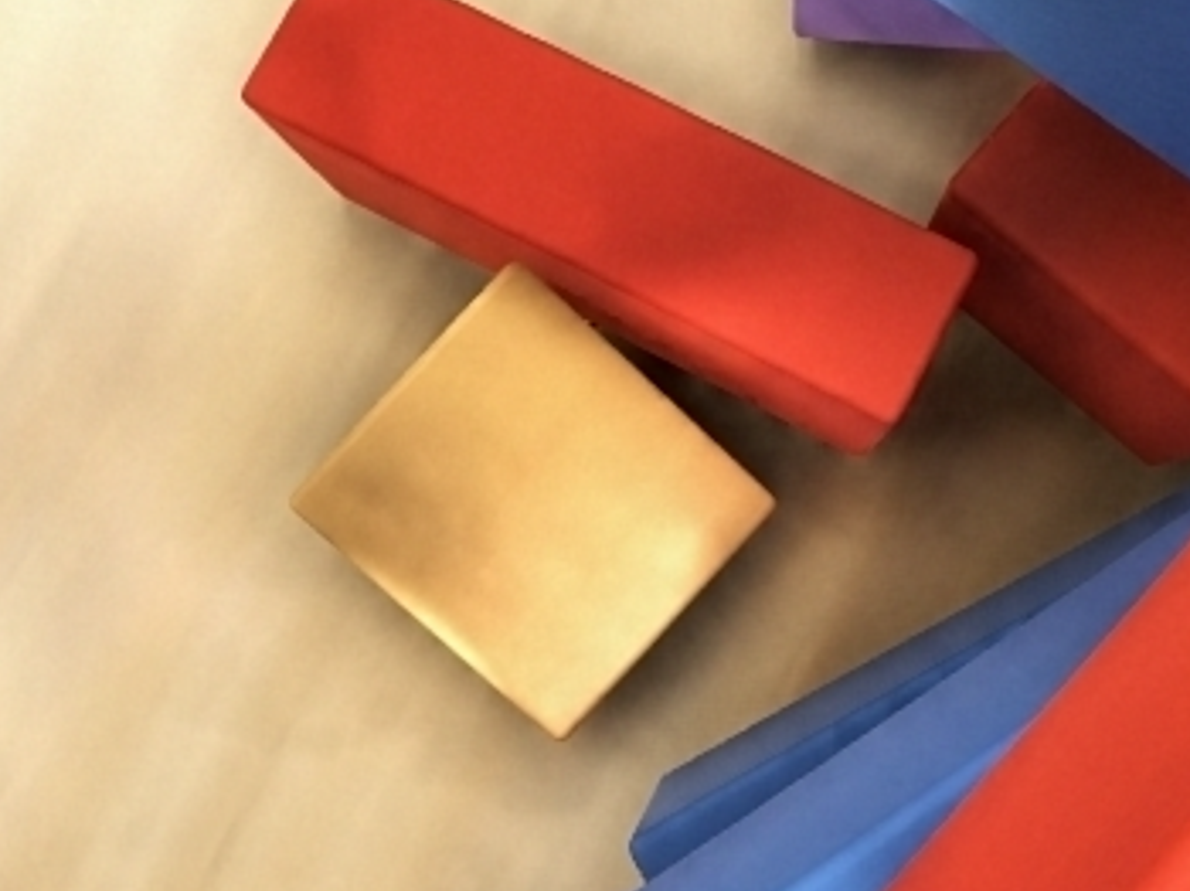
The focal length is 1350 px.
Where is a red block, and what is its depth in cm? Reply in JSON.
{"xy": [552, 188], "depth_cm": 12.9}
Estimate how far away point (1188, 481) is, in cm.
15.9
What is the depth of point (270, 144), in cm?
16.9
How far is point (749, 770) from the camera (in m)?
0.123
